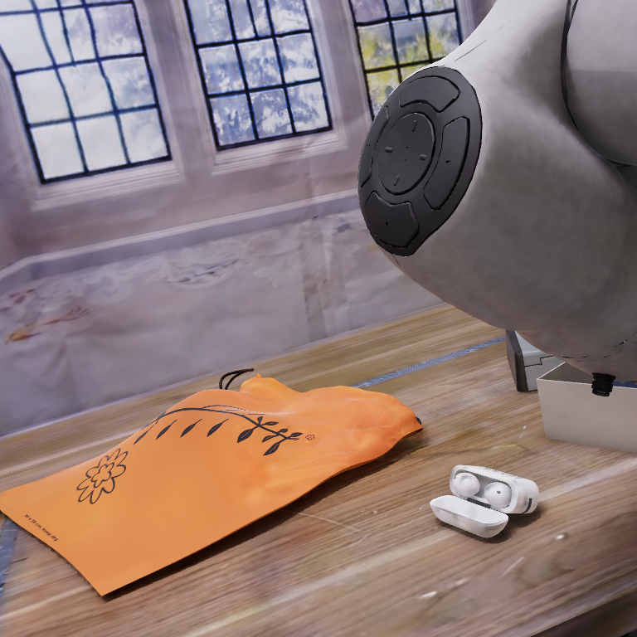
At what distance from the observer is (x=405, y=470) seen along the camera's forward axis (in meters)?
0.59

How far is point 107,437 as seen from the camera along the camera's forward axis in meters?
0.86

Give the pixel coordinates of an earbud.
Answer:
(497, 498)

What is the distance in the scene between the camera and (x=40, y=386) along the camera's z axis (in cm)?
99.8

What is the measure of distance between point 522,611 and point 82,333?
0.77 metres

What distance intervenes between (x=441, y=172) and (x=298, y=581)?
0.31 metres

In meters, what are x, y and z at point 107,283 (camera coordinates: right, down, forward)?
(-0.289, -0.048, 0.992)

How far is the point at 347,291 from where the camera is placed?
3.626 ft

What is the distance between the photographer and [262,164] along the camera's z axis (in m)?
1.02

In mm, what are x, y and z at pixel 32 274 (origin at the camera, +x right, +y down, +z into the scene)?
(-381, -58, 966)

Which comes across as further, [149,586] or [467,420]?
[467,420]

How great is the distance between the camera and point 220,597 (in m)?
0.47

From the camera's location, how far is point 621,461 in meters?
0.52

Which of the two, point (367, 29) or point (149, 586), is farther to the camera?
point (367, 29)

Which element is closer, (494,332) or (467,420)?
(467,420)

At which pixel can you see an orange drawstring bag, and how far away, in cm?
(116, 533), 57.3 cm

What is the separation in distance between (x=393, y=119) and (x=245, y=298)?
2.555ft

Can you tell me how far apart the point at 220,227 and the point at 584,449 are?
2.018ft

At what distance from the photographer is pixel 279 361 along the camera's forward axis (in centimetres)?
102.9
